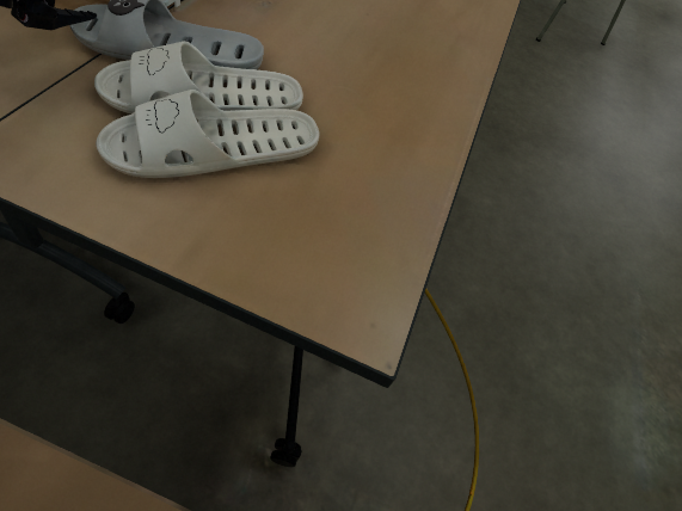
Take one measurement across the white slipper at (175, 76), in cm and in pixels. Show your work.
Physical size ~ 25.2 cm
Opposite edges: (94, 79), (285, 74)
Size in the image = sqrt((285 - 94)**2 + (79 - 74)**2) = 191 px
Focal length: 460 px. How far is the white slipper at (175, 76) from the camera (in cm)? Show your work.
Depth = focal length * physical size / size in the image = 460 * 25.2 / 191 = 60.7 cm
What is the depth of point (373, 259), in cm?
55.1
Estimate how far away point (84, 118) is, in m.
0.581
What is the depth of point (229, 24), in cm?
77.1
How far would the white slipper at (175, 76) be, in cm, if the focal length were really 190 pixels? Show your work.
Depth = focal length * physical size / size in the image = 190 * 25.2 / 191 = 25.1 cm
